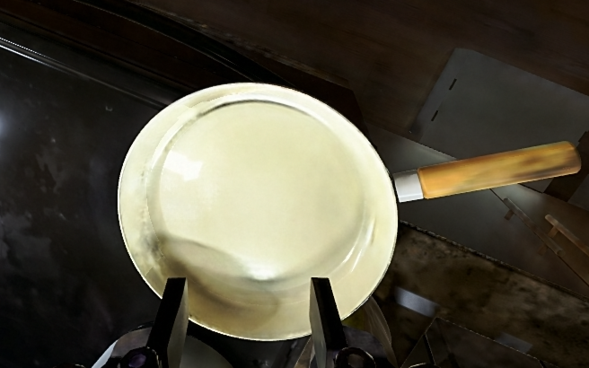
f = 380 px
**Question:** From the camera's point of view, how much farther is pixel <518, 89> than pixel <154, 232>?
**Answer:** by 658 mm

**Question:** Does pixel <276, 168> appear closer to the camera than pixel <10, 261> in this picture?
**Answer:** yes

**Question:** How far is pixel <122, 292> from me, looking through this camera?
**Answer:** Somewhere near 522 mm.

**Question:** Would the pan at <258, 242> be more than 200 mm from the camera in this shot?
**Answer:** yes

